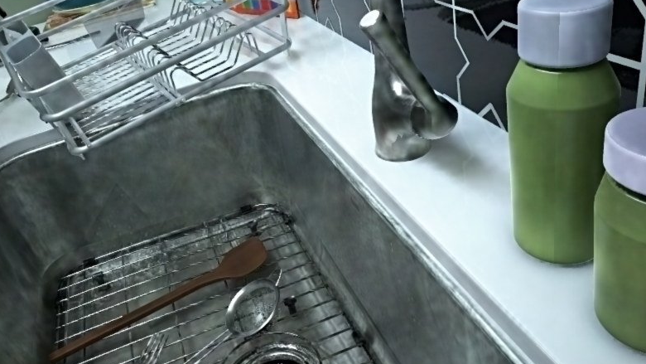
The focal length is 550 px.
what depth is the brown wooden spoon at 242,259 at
About 77.9 cm.

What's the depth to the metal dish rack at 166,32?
About 66.4 cm.

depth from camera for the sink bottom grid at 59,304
About 76.8 cm.

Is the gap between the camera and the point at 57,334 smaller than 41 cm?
No.

